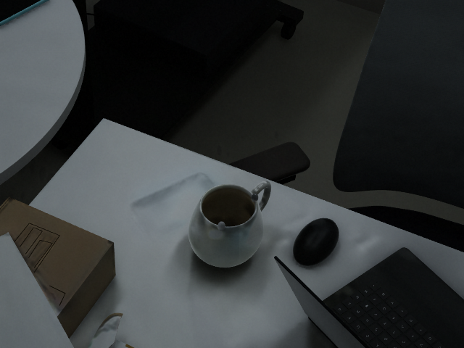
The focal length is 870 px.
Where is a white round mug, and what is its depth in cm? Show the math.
Position in the image: (217, 229)
Edges: (219, 266), (234, 184)
Apparent size = √((234 − 219)² + (266 − 184)²) = 83 px
Physical size ≈ 12.6 cm
Distance from the camera = focal length × physical size ÷ apparent size = 870 × 12.6 ÷ 83 = 132.1 cm
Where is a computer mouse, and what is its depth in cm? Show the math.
Position in the image: (322, 235)
Edges: (303, 229), (329, 255)
Apparent size = √((329 − 303)² + (255 − 229)²) = 37 px
Physical size ≈ 5.9 cm
Distance from the camera = focal length × physical size ÷ apparent size = 870 × 5.9 ÷ 37 = 138.7 cm
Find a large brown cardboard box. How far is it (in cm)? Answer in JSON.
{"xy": [72, 279], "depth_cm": 120.7}
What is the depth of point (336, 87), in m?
2.77
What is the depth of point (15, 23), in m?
1.71
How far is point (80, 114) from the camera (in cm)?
235.7
